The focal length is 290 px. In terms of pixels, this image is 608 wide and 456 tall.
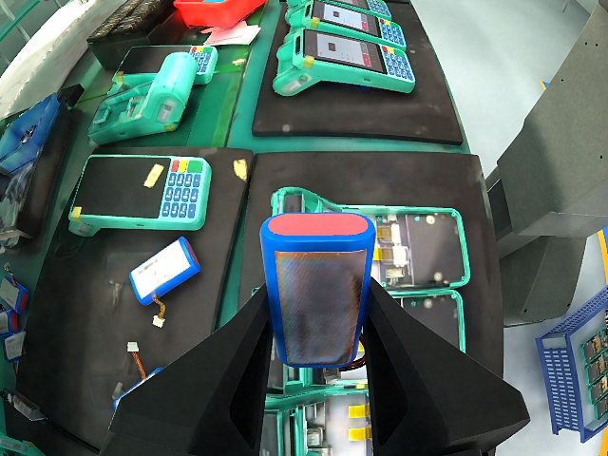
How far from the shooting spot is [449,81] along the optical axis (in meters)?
1.38

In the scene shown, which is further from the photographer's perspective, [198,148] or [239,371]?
[198,148]

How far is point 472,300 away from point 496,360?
2.54 inches

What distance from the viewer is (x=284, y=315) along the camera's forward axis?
0.324ft

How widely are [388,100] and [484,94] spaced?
150.1 cm

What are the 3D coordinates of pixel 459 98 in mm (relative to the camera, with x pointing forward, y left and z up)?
(1324, -839, 700)

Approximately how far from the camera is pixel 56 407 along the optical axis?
0.20 meters

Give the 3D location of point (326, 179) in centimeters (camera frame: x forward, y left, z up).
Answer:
(29.1, -2.2, 4.9)

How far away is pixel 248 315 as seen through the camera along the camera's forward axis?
0.276ft

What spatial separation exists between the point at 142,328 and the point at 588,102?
0.58 meters

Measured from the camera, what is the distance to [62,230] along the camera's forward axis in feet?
0.93

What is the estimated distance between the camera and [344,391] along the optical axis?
0.20 metres

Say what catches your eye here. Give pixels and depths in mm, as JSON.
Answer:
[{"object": "blue crate", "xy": [570, 388], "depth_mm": 538}, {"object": "teal payment terminal", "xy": [148, 205], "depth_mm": 249}, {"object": "blue battery", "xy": [302, 284], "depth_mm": 90}]

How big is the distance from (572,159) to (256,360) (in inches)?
17.95

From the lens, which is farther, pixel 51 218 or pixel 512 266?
pixel 512 266

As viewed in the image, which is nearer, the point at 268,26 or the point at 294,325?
the point at 294,325

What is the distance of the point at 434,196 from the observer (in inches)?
10.87

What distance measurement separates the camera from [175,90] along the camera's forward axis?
0.897ft
